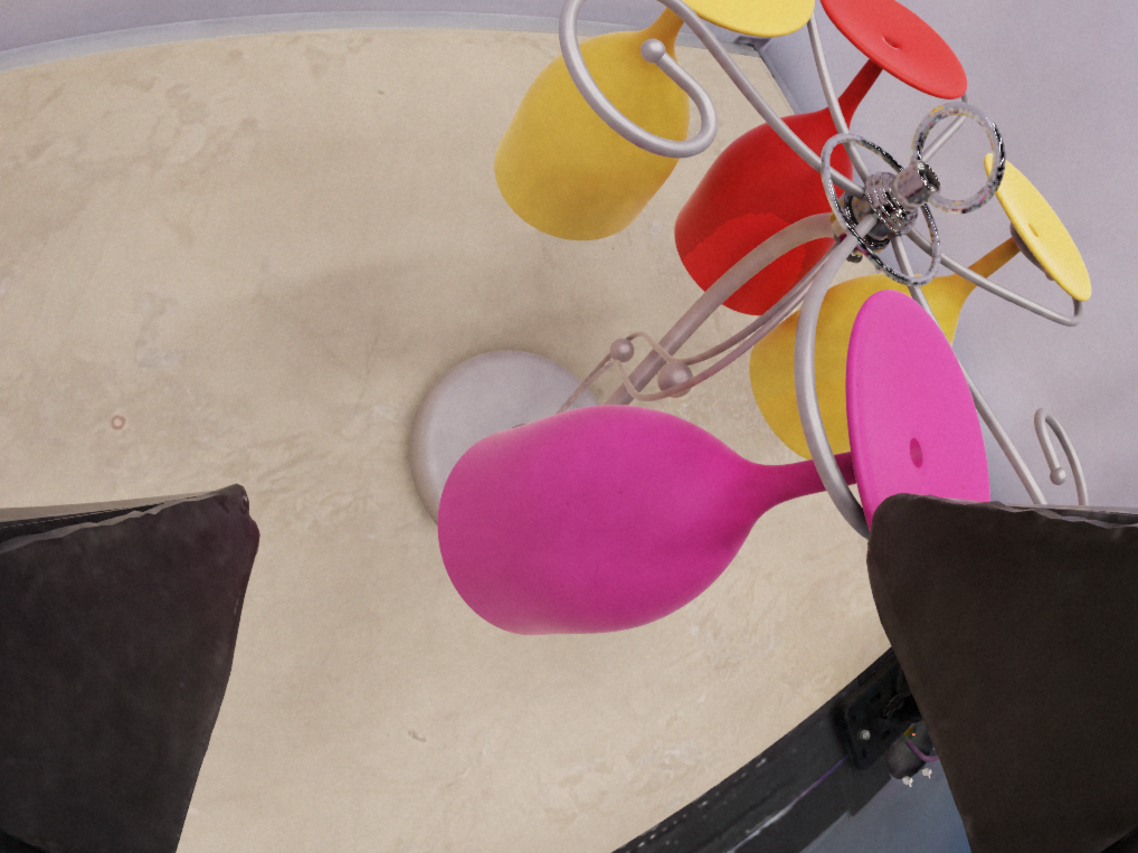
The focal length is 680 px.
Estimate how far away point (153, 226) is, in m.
0.420
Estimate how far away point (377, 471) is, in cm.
43.3
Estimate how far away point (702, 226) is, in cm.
34.0
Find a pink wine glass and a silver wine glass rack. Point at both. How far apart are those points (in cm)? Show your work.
Pink wine glass: pixel (520, 506), depth ≈ 20.7 cm
Silver wine glass rack: pixel (457, 416), depth ≈ 44.3 cm
Difference across the image ≈ 4.7 cm
Depth difference = 44.3 - 20.7 = 23.6 cm
Distance = √(difference across the image² + depth difference²) = √(4.7² + 23.6²) = 24.1 cm
